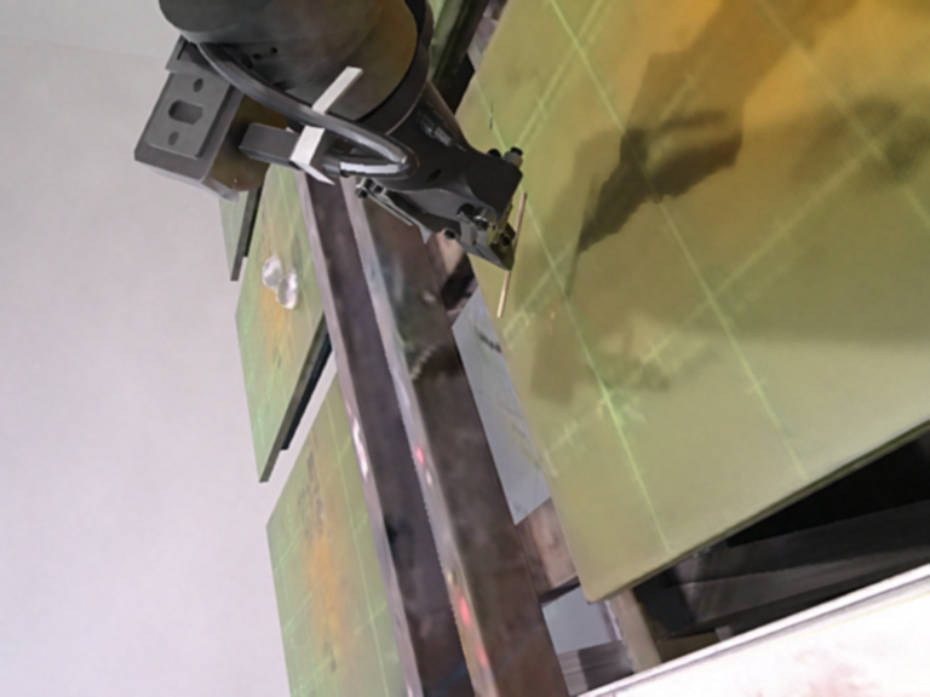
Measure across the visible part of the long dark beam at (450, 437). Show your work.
Actual size: about 6.3 cm
Endpoints: (411, 450), (482, 427)
Size in the image = sqrt((482 - 411)^2 + (450 - 427)^2) = 75 px
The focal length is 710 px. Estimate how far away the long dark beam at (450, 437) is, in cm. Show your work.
Distance from the camera = focal length * actual size / size in the image = 710 * 6.3 / 75 = 59.6 cm
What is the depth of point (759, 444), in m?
0.34
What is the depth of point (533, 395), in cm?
51.5
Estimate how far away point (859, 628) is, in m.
0.27
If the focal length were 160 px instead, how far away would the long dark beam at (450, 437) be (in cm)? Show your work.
Distance from the camera = focal length * actual size / size in the image = 160 * 6.3 / 75 = 13.4 cm
